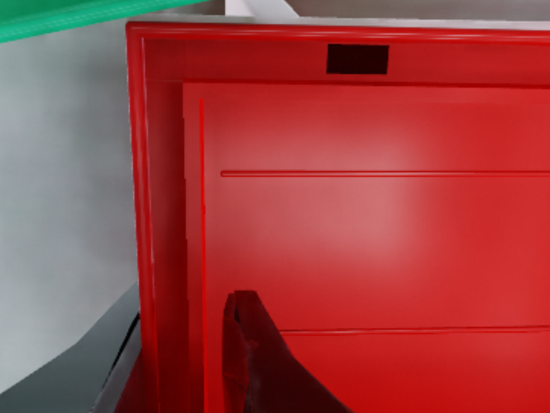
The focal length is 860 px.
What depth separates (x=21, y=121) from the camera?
0.174 m

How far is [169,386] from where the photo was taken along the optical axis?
0.117m

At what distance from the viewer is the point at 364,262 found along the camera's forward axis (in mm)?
189

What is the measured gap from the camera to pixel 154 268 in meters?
0.110

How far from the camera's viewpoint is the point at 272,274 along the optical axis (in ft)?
0.616

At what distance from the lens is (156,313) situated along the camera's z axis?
0.112 m
